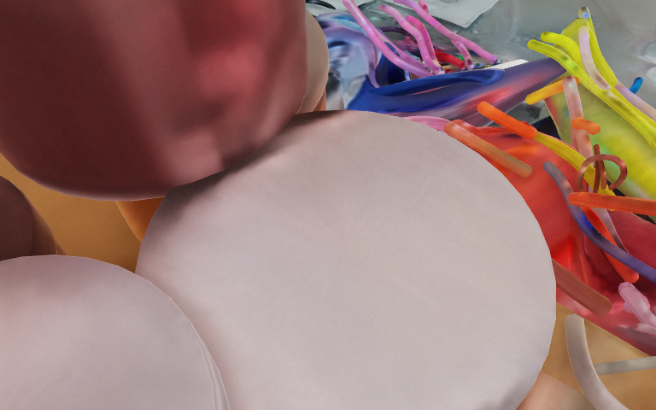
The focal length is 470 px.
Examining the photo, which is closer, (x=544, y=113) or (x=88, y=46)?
(x=88, y=46)

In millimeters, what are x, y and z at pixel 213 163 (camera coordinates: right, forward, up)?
(-20, 83, 7)

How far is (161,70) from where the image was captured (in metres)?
0.07

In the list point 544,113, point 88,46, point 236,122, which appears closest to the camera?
point 88,46

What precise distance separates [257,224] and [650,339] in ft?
0.65

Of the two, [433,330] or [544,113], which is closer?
[433,330]

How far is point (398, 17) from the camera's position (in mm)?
432

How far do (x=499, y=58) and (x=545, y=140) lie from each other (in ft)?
0.70

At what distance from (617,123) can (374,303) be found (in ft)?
0.93

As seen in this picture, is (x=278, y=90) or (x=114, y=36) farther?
(x=278, y=90)

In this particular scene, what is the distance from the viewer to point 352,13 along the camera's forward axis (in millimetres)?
335

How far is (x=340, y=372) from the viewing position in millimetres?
63

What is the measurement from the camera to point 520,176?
0.24 metres

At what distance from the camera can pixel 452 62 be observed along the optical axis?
0.40m

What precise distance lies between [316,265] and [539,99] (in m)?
0.26

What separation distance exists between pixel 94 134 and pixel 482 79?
0.986 feet

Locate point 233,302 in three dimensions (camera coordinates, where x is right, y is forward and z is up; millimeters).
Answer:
(-14, 69, -14)

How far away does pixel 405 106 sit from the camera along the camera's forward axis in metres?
0.34

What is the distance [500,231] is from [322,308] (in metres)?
0.03

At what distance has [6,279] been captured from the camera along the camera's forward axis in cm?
6.2

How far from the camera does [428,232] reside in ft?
0.25

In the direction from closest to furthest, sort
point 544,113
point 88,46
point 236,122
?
point 88,46, point 236,122, point 544,113

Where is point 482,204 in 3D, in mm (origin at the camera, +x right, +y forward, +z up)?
(26, 80, 0)
